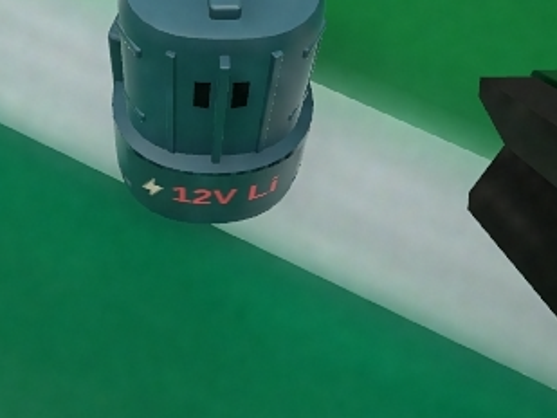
Question: Along the optical axis, what's the offset from the spot at pixel 543,184 to the blue cylinder @ 186,134? Use a full sentence.
Answer: The offset in depth of the blue cylinder @ 186,134 relative to the spot at pixel 543,184 is 5.8 cm.

Question: Camera-to-spot at pixel 137,145 range? Use a full sentence.
Answer: Seen from the camera, the spot at pixel 137,145 lies at a depth of 17.5 cm.

Question: Which is nearer to us in this shot, the spot at pixel 114,53 or the spot at pixel 507,242? Use a full sentence.
Answer: Checking the spot at pixel 114,53 against the spot at pixel 507,242, the one with less depth is the spot at pixel 507,242.

Question: Camera distance of the spot at pixel 282,63? Use a full sentence.
Answer: In camera coordinates, the spot at pixel 282,63 has a depth of 14.8 cm.

Question: please estimate depth for the spot at pixel 114,60
Use a full sentence.
Answer: The estimated depth of the spot at pixel 114,60 from the camera is 17.3 cm.

Question: What's the camera's distance to the spot at pixel 148,139? Use a full sentence.
Answer: The spot at pixel 148,139 appears at a camera distance of 17.4 cm.

Question: What's the length of the vector from the spot at pixel 114,60 to the blue cylinder @ 186,134? Use a full sentence.
Answer: distance from the spot at pixel 114,60 to the blue cylinder @ 186,134 is roughly 2.4 cm

